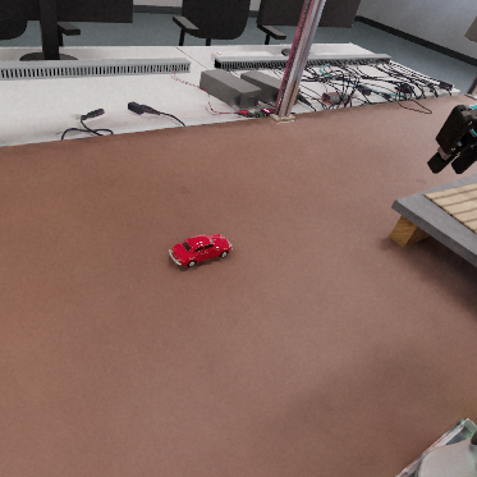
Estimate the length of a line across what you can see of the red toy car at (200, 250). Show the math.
Real span ≈ 4.6 cm
Opposite edges: (196, 235), (203, 259)
Apparent span = sqrt((203 - 196)^2 + (259 - 235)^2) = 25 px
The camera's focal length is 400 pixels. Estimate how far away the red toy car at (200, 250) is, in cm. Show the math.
Depth = focal length * real span / apparent span = 400 * 4.6 / 25 = 73.6 cm
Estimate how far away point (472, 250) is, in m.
0.739
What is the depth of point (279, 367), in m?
0.591
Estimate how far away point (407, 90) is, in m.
1.735
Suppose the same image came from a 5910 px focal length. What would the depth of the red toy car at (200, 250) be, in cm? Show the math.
Depth = focal length * real span / apparent span = 5910 * 4.6 / 25 = 1087.4 cm
